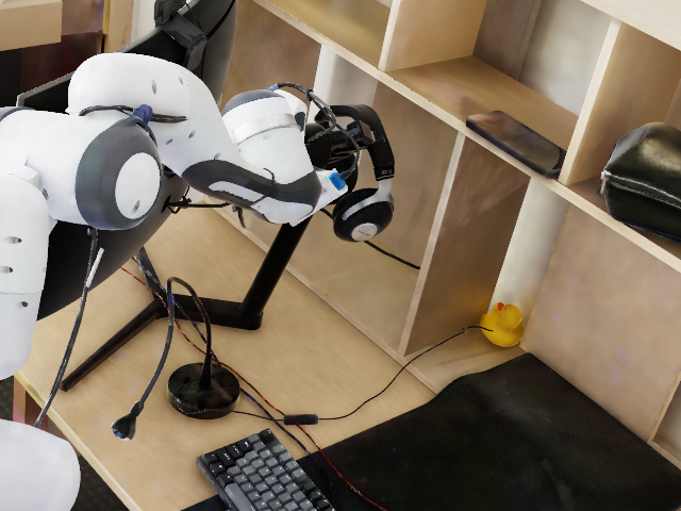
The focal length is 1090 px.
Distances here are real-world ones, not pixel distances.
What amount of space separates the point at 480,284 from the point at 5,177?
1119 mm

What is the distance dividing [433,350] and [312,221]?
17.60 inches

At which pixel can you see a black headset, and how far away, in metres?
[353, 213], 1.740 metres

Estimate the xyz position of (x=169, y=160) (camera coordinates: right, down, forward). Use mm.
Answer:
(-201, -112, 1281)

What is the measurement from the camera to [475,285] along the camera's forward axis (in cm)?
199.9

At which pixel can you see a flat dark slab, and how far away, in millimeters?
[517, 135], 1670 millimeters

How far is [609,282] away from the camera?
1861 millimetres

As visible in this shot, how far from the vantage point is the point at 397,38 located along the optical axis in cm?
179.3

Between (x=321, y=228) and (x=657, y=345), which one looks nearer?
(x=657, y=345)

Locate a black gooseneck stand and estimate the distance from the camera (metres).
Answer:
[199, 393], 1.776 metres

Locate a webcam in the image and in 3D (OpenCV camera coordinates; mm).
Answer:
(186,30), at (-237, -348, 1682)

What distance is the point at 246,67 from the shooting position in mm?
2168

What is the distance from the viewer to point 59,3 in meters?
2.596

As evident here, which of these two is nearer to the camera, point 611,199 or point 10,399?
point 611,199

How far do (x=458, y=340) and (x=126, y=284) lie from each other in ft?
2.055

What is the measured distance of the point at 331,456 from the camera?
173.7cm

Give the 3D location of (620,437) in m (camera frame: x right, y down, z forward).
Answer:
(0.486, 0.315, 1.880)

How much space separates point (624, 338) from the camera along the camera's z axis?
1.866 m

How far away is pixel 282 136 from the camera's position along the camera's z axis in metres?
1.445

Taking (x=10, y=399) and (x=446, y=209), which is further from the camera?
(x=10, y=399)

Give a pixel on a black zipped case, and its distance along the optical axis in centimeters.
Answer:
(663, 192), 145.6 centimeters

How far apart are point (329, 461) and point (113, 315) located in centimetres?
49.4
